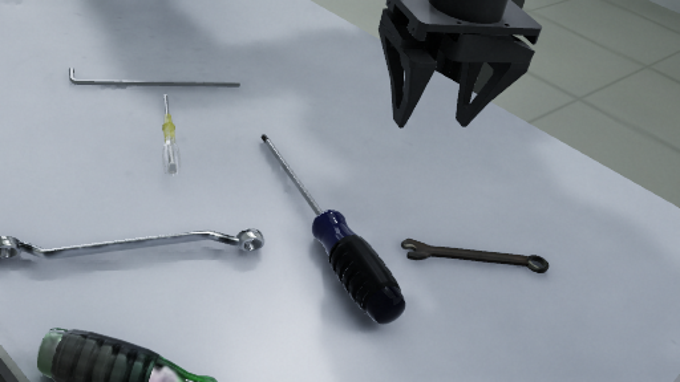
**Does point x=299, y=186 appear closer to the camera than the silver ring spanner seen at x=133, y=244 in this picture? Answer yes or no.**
No

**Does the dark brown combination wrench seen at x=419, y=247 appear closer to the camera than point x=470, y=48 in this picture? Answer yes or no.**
No

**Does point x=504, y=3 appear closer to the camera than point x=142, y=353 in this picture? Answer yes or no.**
No

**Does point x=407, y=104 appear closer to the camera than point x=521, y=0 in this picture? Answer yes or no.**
Yes

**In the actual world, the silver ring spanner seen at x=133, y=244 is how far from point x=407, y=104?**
229 millimeters

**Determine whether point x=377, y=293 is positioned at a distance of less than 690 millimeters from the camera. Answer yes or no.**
Yes

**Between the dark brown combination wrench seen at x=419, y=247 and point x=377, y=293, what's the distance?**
107 millimeters

